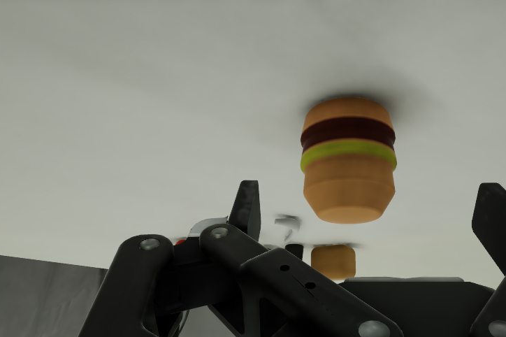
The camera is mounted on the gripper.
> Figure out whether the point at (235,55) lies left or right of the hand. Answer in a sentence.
To line up with the point at (235,55), the gripper must shift left.
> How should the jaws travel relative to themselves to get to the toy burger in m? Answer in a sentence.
In the end effector's own frame, reaching the toy burger takes a move of 0.002 metres left, 0.005 metres up and 0.034 metres forward.
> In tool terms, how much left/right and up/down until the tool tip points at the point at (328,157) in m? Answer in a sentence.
In the wrist camera view, aligning the jaws with the point at (328,157) takes a move of 0.013 metres left and 0.001 metres up.
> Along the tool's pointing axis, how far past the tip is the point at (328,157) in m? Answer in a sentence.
Measured along the approach axis, the fingertips are short of the point at (328,157) by 0.036 metres.
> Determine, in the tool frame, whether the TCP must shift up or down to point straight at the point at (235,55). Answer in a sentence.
For pointing at the point at (235,55), the required vertical shift in the tool frame is up.
